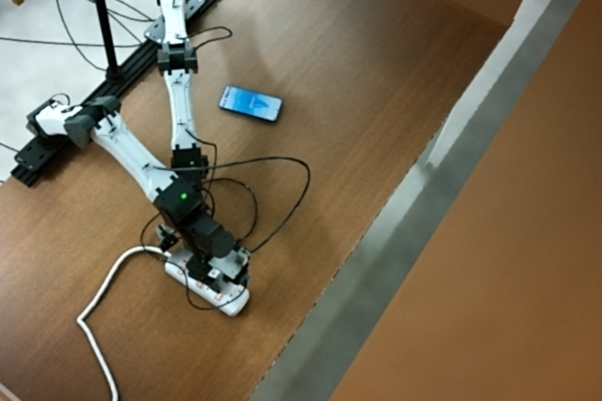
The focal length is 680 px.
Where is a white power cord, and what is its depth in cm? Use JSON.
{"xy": [109, 378], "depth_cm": 147.8}
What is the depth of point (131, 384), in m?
1.485
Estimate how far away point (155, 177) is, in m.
1.319
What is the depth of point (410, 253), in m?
2.478
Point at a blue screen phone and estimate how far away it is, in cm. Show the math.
Location: (262, 105)
Opposite edges: (222, 96), (279, 111)
Apparent size = sqrt((279 - 222)**2 + (111 - 96)**2) = 59 px
Real size ~ 15.9 cm
Depth = focal length * real size / apparent size = 680 * 15.9 / 59 = 183.3 cm
